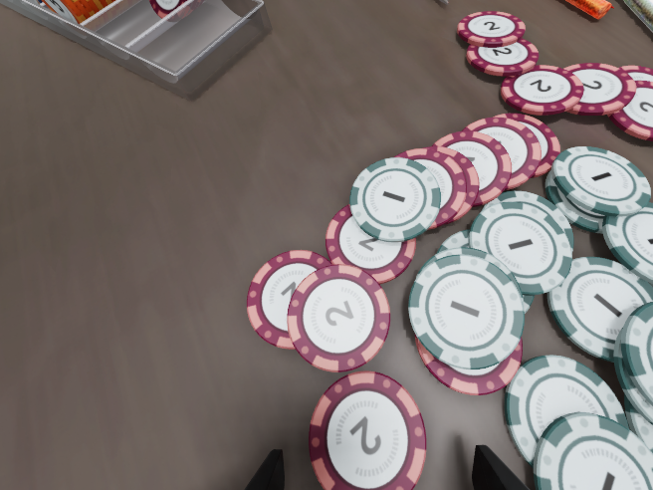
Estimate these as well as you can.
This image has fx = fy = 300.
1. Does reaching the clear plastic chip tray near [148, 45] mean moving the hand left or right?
Left.
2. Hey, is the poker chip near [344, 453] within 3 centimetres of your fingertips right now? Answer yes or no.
Yes.
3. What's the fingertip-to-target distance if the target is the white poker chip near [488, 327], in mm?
Approx. 55 millimetres.
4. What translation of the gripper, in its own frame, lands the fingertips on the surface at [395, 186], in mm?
Right 11 millimetres, up 75 millimetres, forward 62 millimetres.
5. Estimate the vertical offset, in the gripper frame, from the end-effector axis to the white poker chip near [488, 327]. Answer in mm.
Up 32 millimetres.
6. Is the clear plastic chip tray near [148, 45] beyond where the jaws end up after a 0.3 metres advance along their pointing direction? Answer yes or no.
No.
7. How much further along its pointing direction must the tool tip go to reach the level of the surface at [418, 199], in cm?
Approx. 5.7 centimetres.
